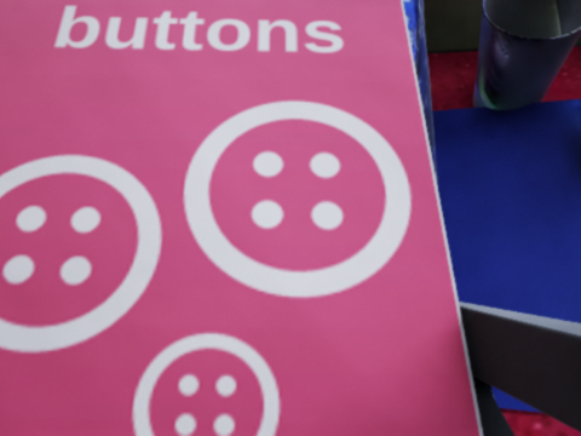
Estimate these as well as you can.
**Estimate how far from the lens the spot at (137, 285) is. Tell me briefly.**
The depth of the spot at (137, 285) is 7.9 cm.

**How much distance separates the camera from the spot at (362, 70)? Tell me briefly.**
The spot at (362, 70) lies at roughly 10.1 cm from the camera.

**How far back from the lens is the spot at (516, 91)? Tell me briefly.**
In camera coordinates, the spot at (516, 91) has a depth of 42.9 cm.

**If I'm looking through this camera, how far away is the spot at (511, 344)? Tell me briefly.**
Looking through the camera, the spot at (511, 344) is about 6.7 cm away.

